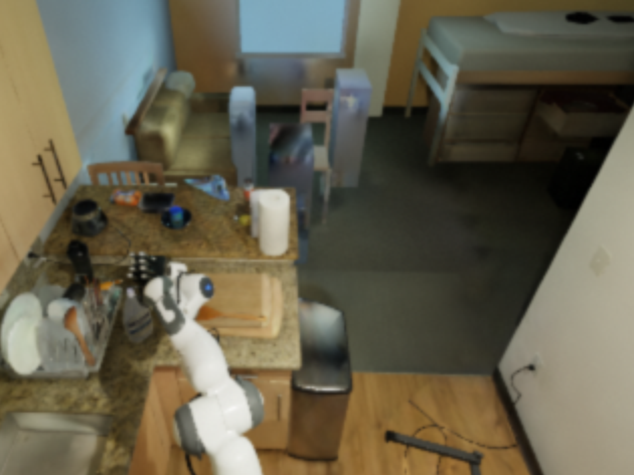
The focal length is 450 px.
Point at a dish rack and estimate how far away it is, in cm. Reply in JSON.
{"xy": [83, 373], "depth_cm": 166.3}
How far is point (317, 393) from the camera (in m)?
1.877
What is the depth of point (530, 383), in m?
2.208
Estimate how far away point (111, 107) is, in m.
3.015
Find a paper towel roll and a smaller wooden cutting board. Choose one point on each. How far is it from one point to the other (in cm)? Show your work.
Paper towel roll: at (274, 220), depth ≈ 192.3 cm
Smaller wooden cutting board: at (244, 286), depth ≈ 201.2 cm
Gap in the image plane ≈ 32.8 cm
Depth gap = 201.2 − 192.3 = 8.9 cm
Straight-line distance = √(gap in the image plane² + depth gap²) = √(32.8² + 8.9²) = 34.0 cm
